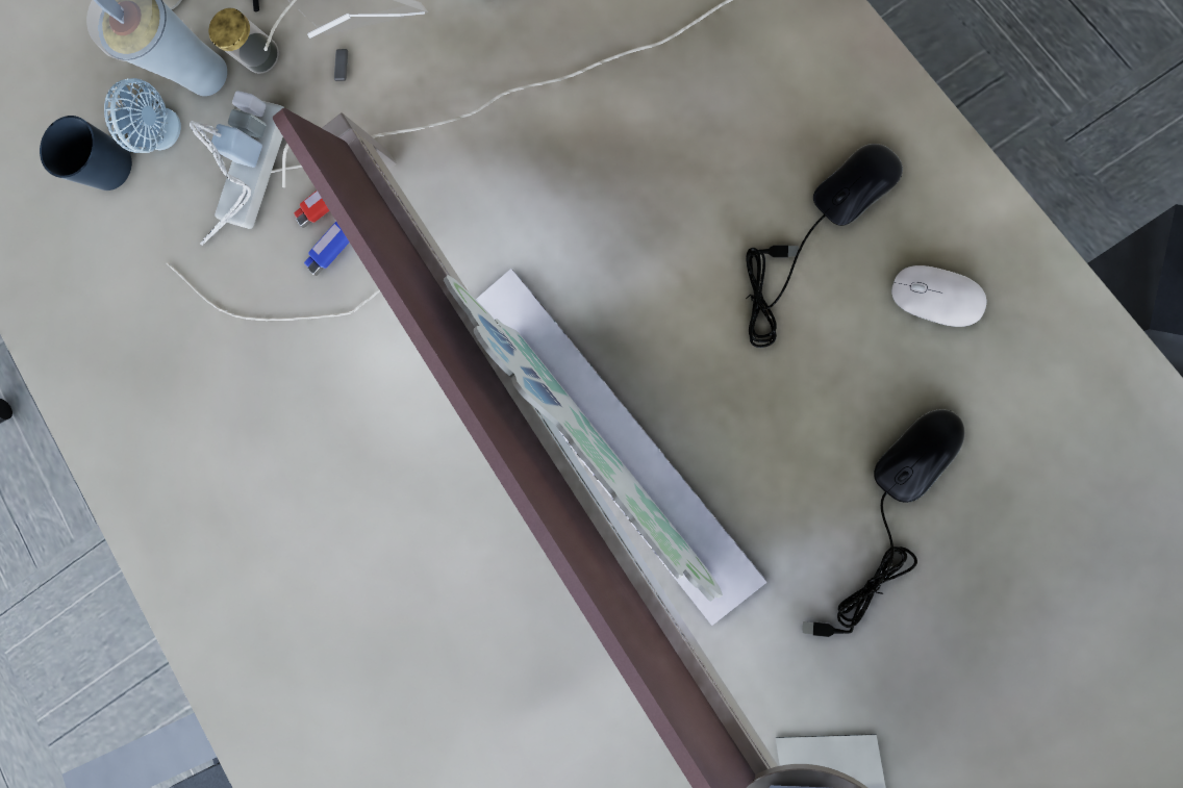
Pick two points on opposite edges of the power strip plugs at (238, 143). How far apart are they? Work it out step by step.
Actual span: about 17.3 cm
Edge pixels: (234, 93), (246, 227)
Span in the image = sqrt((246 - 234)^2 + (227 - 93)^2) = 135 px
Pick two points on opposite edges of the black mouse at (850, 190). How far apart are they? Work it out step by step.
Actual span: about 10.2 cm
Edge pixels: (825, 215), (893, 151)
Span in the image = sqrt((893 - 825)^2 + (215 - 151)^2) = 93 px
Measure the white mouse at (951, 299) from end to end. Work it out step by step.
Actual span: about 10.0 cm
Edge pixels: (894, 280), (984, 310)
Span in the image = sqrt((984 - 894)^2 + (310 - 280)^2) = 95 px
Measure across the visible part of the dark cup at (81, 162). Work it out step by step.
Actual span: about 7.9 cm
Edge pixels: (72, 181), (99, 129)
Span in the image = sqrt((99 - 72)^2 + (181 - 129)^2) = 59 px
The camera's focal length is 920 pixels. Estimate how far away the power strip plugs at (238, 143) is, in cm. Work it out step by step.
Distance from the camera = focal length * actual span / span in the image = 920 * 17.3 / 135 = 117.9 cm
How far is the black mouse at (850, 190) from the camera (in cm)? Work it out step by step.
Distance from the camera = focal length * actual span / span in the image = 920 * 10.2 / 93 = 100.9 cm
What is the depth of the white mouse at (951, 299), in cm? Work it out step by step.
Distance from the camera = focal length * actual span / span in the image = 920 * 10.0 / 95 = 96.8 cm
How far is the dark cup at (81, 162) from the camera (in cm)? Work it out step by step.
Distance from the camera = focal length * actual span / span in the image = 920 * 7.9 / 59 = 123.2 cm
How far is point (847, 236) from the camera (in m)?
1.07
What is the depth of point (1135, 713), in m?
0.95
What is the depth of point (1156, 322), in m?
0.99
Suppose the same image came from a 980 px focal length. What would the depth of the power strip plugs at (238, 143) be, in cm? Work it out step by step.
Distance from the camera = focal length * actual span / span in the image = 980 * 17.3 / 135 = 125.6 cm
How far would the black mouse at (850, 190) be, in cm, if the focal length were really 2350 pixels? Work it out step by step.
Distance from the camera = focal length * actual span / span in the image = 2350 * 10.2 / 93 = 257.7 cm
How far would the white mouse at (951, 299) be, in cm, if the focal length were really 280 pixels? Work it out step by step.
Distance from the camera = focal length * actual span / span in the image = 280 * 10.0 / 95 = 29.5 cm
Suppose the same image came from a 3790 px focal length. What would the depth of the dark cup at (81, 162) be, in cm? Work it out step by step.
Distance from the camera = focal length * actual span / span in the image = 3790 * 7.9 / 59 = 507.5 cm
